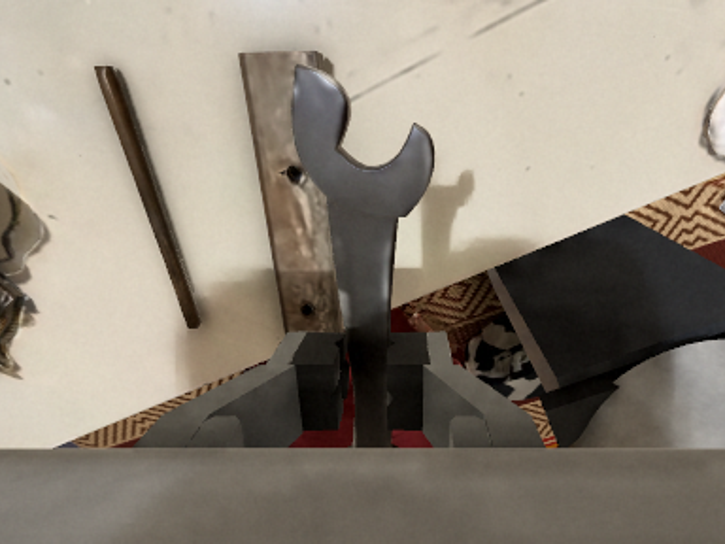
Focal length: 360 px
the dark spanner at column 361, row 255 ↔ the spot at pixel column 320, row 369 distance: 1.0 inches
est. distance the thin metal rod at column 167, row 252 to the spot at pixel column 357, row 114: 4.6 inches
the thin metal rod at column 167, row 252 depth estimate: 7.6 inches
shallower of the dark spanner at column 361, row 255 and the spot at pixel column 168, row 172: The dark spanner at column 361, row 255
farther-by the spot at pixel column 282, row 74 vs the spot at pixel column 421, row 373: 2.6 inches
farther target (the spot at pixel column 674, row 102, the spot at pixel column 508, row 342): The spot at pixel column 508, row 342
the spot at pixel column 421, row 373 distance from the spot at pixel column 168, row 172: 6.4 inches
